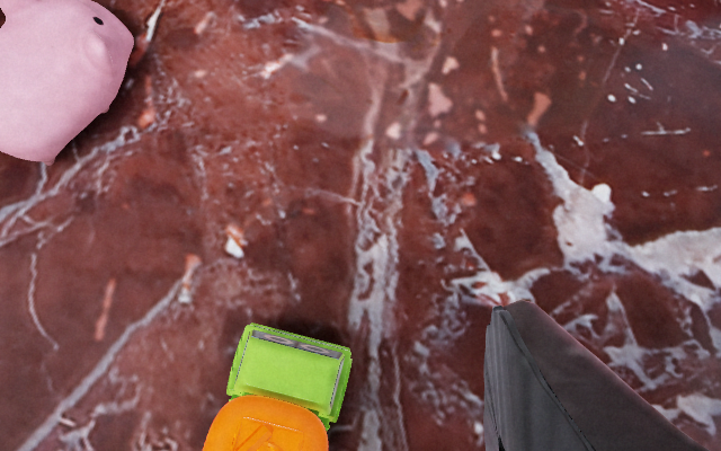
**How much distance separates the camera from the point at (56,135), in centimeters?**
Somewhere near 20 centimeters.

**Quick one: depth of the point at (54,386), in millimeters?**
Close to 202 millimeters.

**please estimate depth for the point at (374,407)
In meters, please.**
About 0.21 meters.

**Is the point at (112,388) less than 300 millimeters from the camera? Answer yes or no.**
Yes

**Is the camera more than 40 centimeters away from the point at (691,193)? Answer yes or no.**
No

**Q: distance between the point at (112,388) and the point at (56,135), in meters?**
About 0.06 meters, straight-line.

